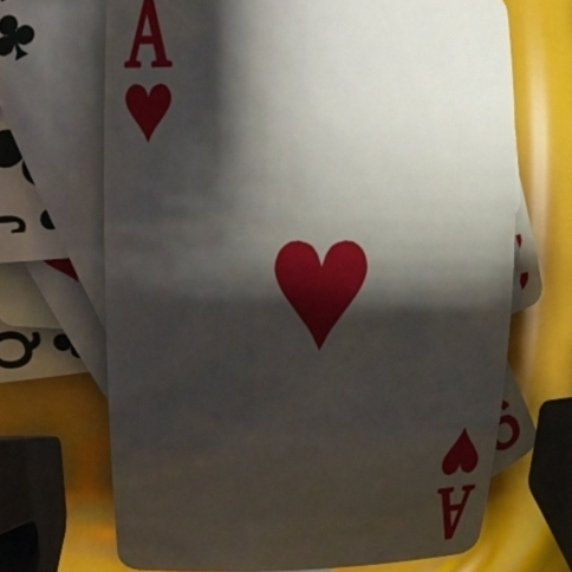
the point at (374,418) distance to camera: 8 centimeters.
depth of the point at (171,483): 8 centimeters.
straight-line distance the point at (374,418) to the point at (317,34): 5 centimeters.
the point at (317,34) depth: 7 centimeters.
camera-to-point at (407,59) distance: 7 centimeters.
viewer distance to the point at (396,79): 8 centimeters.
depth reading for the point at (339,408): 8 centimeters.
